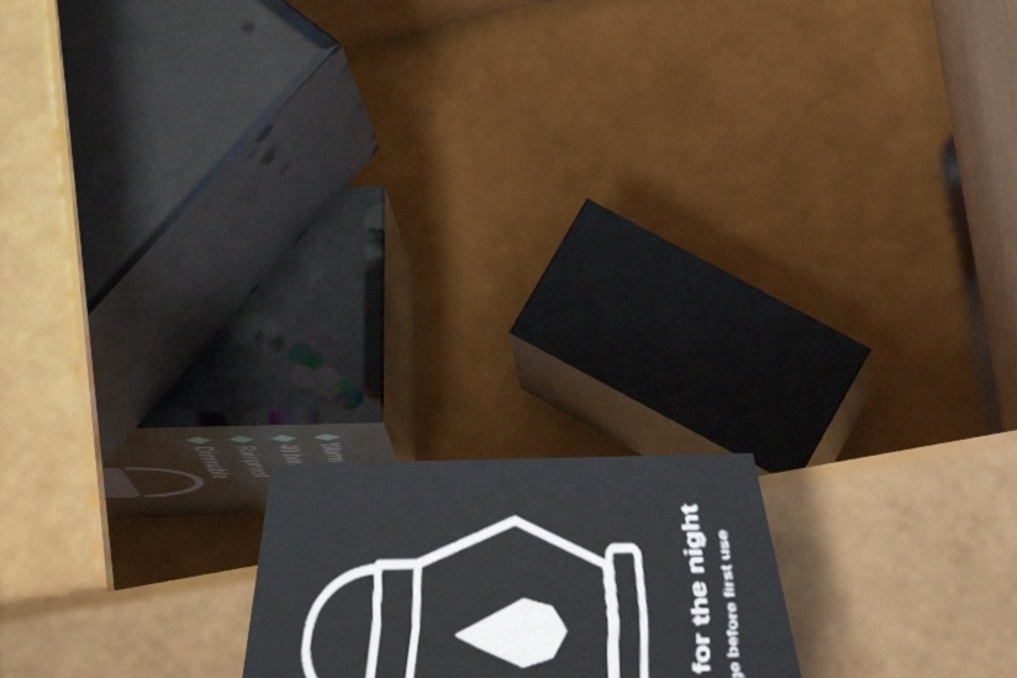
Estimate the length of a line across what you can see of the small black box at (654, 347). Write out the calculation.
Physical size: about 10.4 cm
Edges: (536, 285), (842, 446)
Size in pixels = sqrt((842 - 536)^2 + (446 - 285)^2) = 346 px
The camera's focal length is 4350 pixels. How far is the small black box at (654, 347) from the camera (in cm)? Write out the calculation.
Depth = focal length * physical size / size in pixels = 4350 * 10.4 / 346 = 130.8 cm
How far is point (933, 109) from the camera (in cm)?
134.0
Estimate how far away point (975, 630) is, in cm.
101.1
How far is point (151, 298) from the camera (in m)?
1.16
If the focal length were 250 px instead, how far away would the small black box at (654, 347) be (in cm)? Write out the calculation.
Depth = focal length * physical size / size in pixels = 250 * 10.4 / 346 = 7.5 cm
